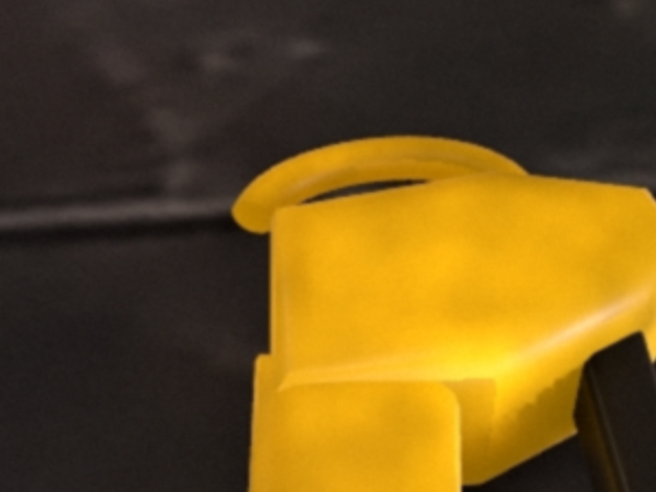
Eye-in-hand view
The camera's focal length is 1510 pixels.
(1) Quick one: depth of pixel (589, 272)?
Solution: roughly 20.8 centimetres
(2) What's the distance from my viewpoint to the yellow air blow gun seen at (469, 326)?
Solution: roughly 20.2 centimetres
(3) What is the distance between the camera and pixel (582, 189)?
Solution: roughly 21.9 centimetres
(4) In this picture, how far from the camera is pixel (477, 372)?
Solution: roughly 20.0 centimetres
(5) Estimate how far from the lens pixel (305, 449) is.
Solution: roughly 19.2 centimetres
